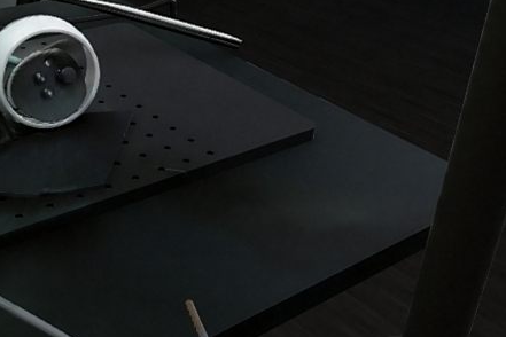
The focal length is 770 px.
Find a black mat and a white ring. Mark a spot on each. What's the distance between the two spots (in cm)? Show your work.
Black mat: pixel (85, 143), depth: about 63.9 cm
White ring: pixel (37, 88), depth: about 64.3 cm
Gap across the image: about 6.1 cm
Depth gap = 64.3 - 63.9 = 0.4 cm
Total distance = sqrt(gap across the image^2 + depth gap^2) = sqrt(6.1^2 + 0.4^2) = 6.1 cm
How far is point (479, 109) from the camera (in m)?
0.347
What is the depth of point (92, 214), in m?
0.572
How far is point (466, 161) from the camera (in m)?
0.359
